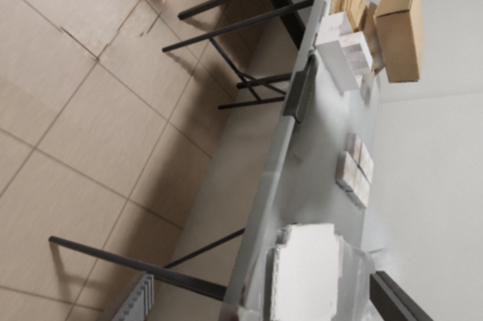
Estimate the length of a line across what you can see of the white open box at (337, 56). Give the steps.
Real size: about 22.9 cm
Endpoints: (328, 15), (345, 91)
Size in pixels = sqrt((345 - 328)^2 + (91 - 15)^2) = 78 px
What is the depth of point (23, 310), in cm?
105.3
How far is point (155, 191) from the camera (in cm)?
149.7
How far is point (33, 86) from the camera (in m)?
1.114
